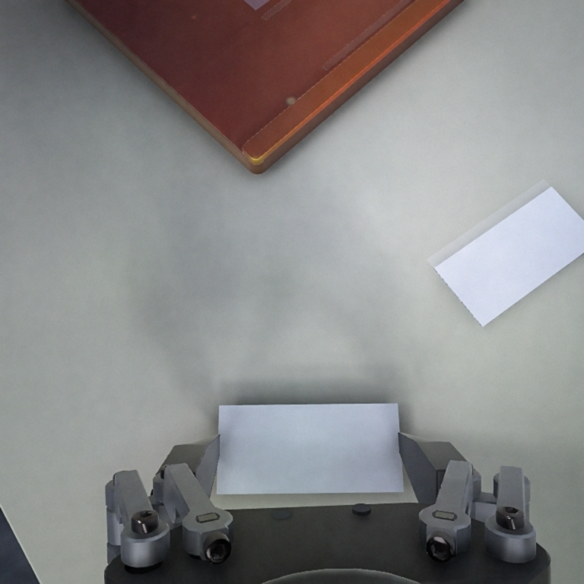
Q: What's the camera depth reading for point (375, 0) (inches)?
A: ~11.5 in
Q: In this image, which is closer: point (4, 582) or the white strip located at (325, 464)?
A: the white strip located at (325, 464)
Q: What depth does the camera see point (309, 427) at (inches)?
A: ~8.8 in
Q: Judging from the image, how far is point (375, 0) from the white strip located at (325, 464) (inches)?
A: ~9.6 in
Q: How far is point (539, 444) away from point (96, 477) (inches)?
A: ~7.6 in
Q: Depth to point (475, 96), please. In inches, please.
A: ~11.4 in
